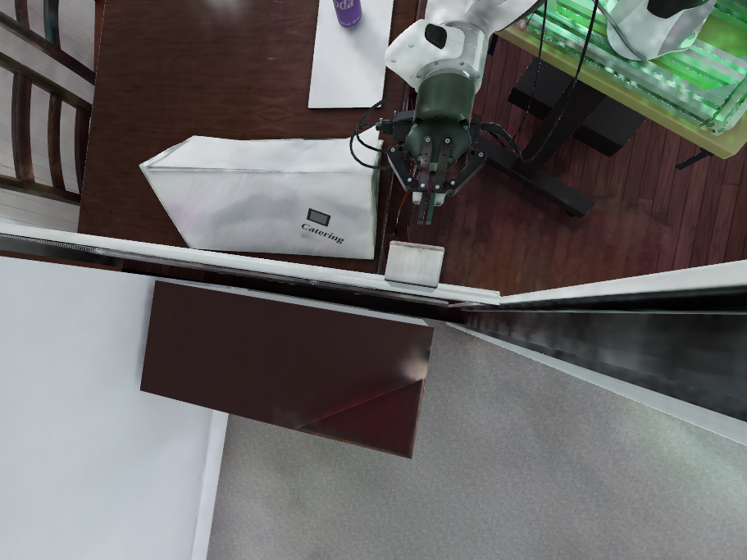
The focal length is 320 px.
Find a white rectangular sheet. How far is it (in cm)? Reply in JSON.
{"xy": [347, 61], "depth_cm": 85.8}
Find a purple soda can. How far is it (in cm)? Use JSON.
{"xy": [350, 15], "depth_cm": 81.3}
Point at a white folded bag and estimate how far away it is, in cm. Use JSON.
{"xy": [242, 201], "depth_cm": 79.0}
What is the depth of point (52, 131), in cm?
113.6
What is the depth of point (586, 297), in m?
0.317
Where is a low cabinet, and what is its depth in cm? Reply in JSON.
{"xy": [295, 343], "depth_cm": 98.7}
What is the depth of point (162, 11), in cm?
98.0
